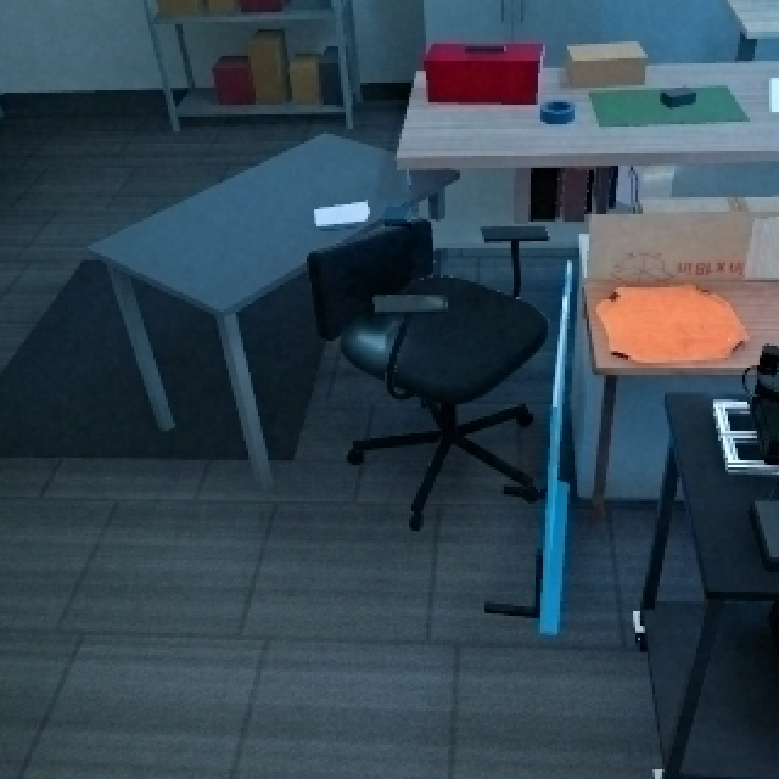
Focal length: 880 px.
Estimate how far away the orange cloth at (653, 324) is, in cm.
194.3
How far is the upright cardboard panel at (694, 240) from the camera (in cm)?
208.7
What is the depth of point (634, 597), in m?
2.356
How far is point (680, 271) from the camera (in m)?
2.083
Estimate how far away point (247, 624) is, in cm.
235.5
